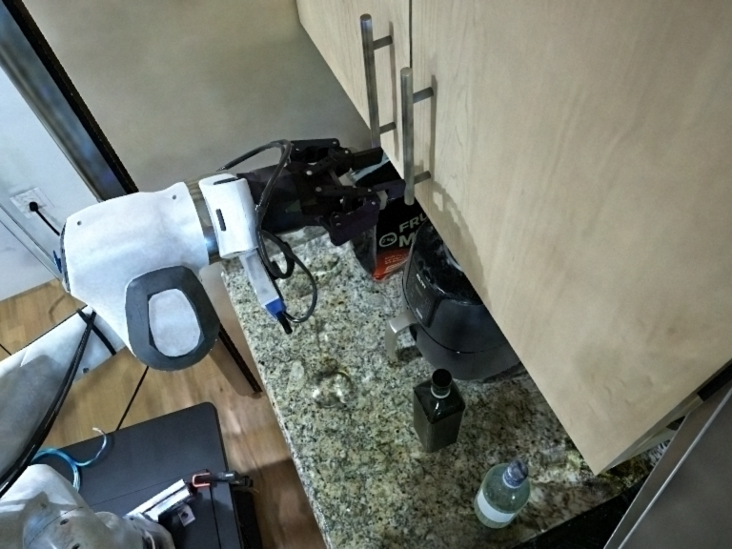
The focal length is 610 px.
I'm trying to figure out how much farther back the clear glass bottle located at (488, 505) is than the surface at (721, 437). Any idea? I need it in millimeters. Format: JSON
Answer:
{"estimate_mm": 677}
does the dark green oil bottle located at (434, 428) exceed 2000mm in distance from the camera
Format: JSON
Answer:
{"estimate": false}
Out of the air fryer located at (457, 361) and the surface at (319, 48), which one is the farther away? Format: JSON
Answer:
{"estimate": "air fryer located at (457, 361)"}
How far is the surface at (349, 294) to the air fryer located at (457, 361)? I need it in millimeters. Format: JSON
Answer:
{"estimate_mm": 339}
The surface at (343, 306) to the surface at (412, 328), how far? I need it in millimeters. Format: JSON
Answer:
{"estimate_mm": 192}
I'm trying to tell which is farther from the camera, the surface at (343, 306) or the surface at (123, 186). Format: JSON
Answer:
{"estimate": "surface at (343, 306)"}
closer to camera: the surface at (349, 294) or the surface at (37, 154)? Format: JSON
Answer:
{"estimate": "surface at (349, 294)"}
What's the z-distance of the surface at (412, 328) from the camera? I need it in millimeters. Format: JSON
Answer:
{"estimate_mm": 1291}
